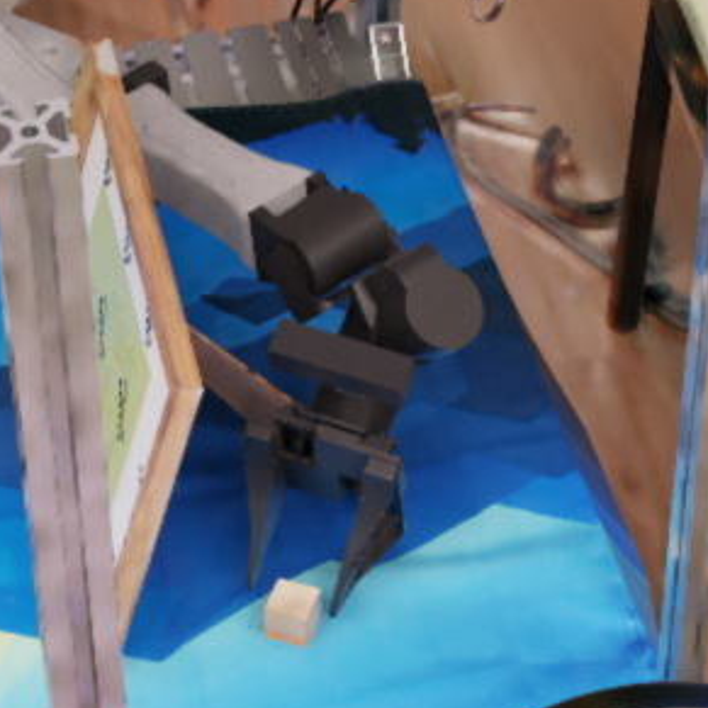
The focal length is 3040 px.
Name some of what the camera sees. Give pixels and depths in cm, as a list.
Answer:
- small wooden cube (302, 609): 199.2 cm

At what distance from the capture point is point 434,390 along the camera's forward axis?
2186 mm

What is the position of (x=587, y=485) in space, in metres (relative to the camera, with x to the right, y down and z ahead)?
(0.163, 0.092, 2.128)

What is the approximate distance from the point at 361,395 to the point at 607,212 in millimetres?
1529

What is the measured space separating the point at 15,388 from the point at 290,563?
0.985 metres

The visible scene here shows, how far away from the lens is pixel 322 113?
2.410m

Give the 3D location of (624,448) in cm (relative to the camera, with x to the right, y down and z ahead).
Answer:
(28.2, 9.9, 317.5)

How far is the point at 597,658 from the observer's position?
2003mm

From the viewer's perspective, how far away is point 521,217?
11.287ft

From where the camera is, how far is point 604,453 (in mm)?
3170

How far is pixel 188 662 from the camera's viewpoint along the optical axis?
6.552 feet

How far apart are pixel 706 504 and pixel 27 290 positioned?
2.437 feet

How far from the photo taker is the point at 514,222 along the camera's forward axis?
3434mm

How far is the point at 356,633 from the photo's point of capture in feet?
6.607
